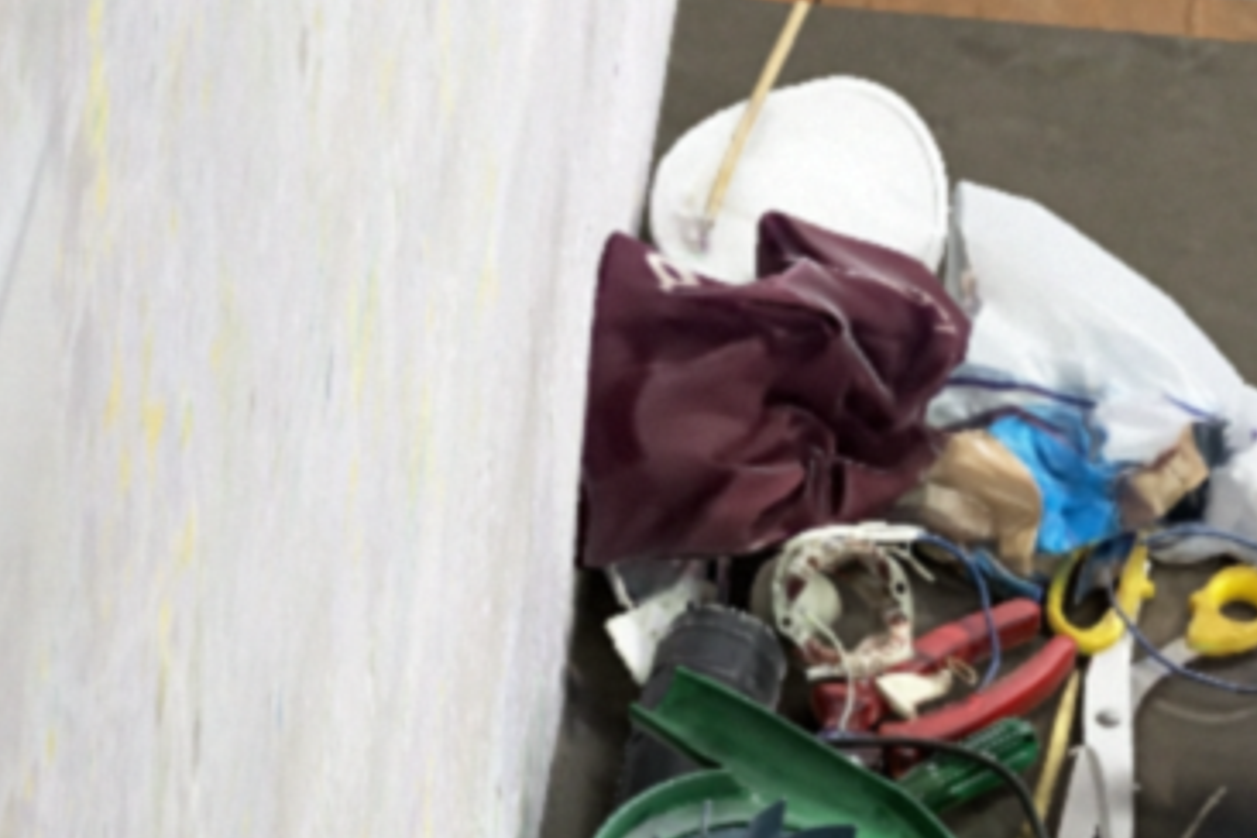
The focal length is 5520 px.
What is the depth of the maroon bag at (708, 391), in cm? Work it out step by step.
Physical span ≈ 17.1 cm
Edge pixels: (587, 384), (926, 405)
Span in the image = √((926 - 587)² + (405 - 384)²) = 340 px
Depth = focal length × physical span / span in the image = 5520 × 17.1 / 340 = 277.6 cm
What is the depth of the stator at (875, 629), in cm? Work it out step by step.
Physical span ≈ 9.2 cm
Edge pixels: (851, 525), (895, 710)
Span in the image = √((895 - 851)² + (710 - 525)²) = 190 px
Depth = focal length × physical span / span in the image = 5520 × 9.2 / 190 = 267.3 cm
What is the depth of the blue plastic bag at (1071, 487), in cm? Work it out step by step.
Physical span ≈ 9.8 cm
Edge pixels: (1038, 406), (1109, 579)
Span in the image = √((1109 - 1038)² + (579 - 406)²) = 187 px
Depth = focal length × physical span / span in the image = 5520 × 9.8 / 187 = 289.3 cm
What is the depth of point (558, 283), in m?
2.46
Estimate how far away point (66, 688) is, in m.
1.23
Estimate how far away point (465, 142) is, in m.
2.01
